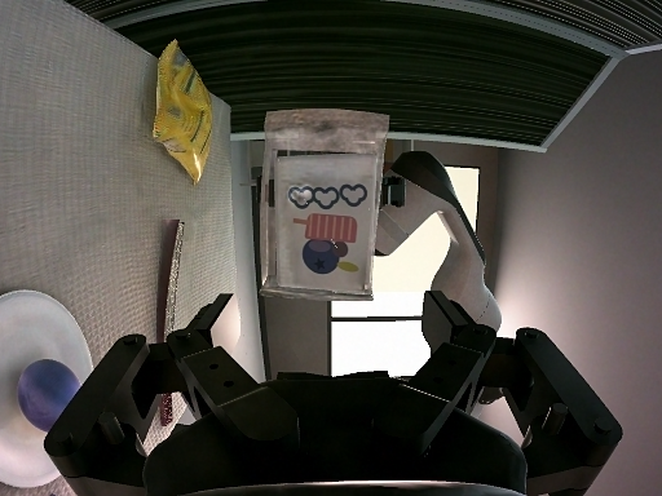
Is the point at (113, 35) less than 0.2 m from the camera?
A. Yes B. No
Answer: B
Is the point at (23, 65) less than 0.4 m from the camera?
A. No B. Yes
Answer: B
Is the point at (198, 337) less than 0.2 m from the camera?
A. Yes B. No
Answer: A
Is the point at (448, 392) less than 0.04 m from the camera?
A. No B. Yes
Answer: A
